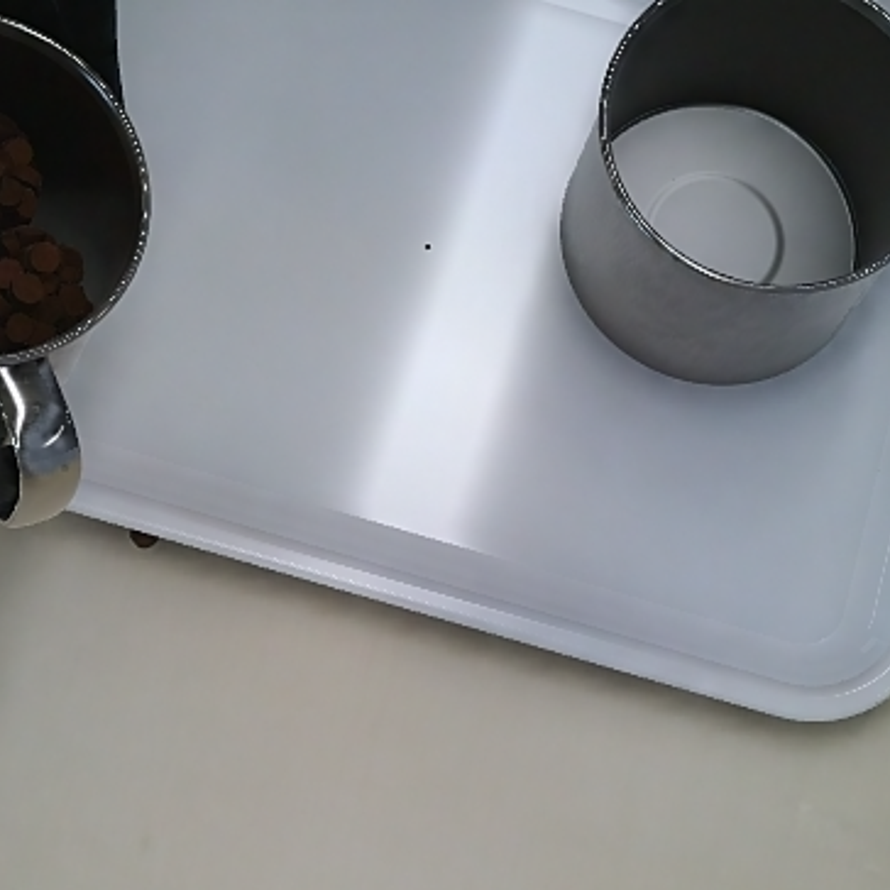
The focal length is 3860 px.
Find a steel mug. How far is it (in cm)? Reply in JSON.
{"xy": [700, 223], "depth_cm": 97.9}
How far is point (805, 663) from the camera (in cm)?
94.7
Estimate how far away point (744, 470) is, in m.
0.963
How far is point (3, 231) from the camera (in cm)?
85.9
